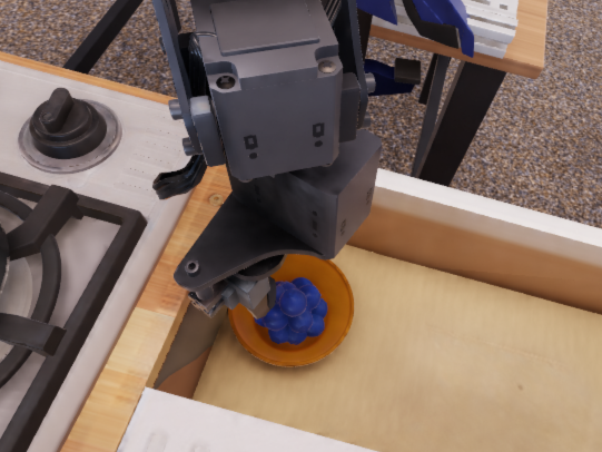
From where the picture was taken, the surface at (67, 52) is about 42.2 in away.
From where the picture was taken, the stove knob at (59, 116) is about 9.6 in away.
Along the camera's viewing axis, the surface at (448, 352) is 12.3 in out.
